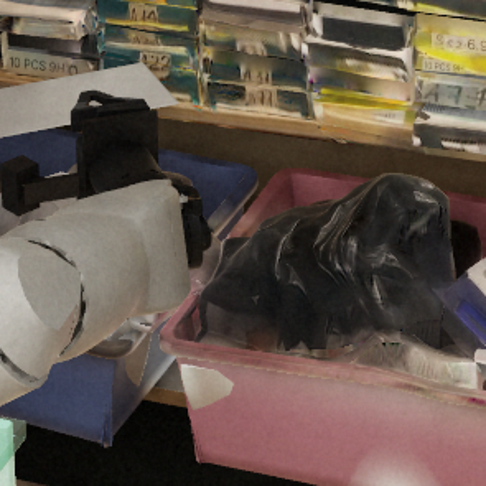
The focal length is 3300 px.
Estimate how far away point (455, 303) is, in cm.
295.9
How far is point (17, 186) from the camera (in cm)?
278.0
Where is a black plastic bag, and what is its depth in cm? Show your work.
Location: (256, 300)
Opposite edges: (334, 199), (346, 352)
Apparent span = √((346 − 334)² + (352 − 199)²) = 153 px
True span ≈ 14.8 cm
Depth = focal length × true span ÷ apparent span = 3300 × 14.8 ÷ 153 = 319.2 cm
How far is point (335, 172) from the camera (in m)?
3.405
